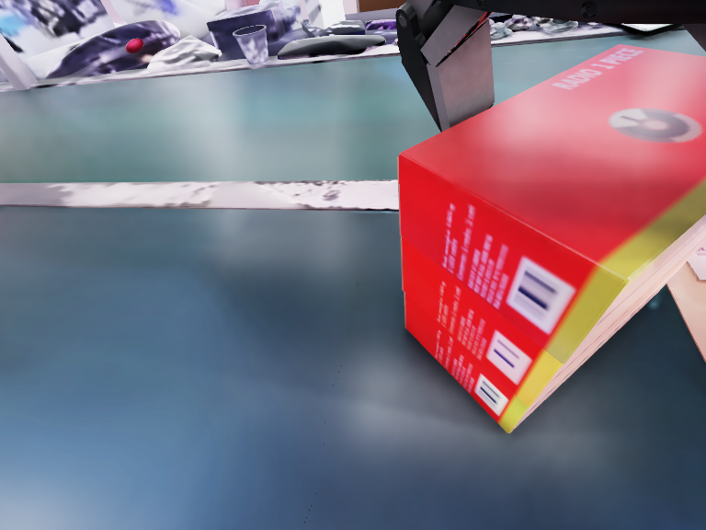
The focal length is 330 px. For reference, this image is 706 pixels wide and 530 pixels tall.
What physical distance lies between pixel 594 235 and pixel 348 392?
0.158m

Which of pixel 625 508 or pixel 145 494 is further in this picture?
pixel 145 494

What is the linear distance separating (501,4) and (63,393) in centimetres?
31.5

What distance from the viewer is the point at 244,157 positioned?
0.427 meters

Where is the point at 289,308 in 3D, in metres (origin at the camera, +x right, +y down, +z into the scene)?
(-0.049, 0.033, 0.250)

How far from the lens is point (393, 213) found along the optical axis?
30.8 cm

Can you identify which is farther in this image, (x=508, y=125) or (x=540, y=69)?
(x=540, y=69)

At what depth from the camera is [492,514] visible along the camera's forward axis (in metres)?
0.154

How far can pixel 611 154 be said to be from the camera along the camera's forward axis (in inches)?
4.25

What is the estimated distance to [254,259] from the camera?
0.291 m

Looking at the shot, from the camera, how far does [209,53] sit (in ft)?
2.429

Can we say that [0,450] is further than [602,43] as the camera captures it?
No

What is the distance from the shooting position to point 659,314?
208 mm

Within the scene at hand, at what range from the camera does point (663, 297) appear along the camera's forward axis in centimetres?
21.6

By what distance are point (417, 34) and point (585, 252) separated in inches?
3.82

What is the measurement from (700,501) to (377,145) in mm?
380

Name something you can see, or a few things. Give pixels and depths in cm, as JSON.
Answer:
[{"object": "cup", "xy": [257, 44], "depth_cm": 65.1}, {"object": "red box", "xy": [587, 197], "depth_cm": 9.6}]

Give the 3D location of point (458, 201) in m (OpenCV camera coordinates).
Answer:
(0.035, -0.021, 0.111)
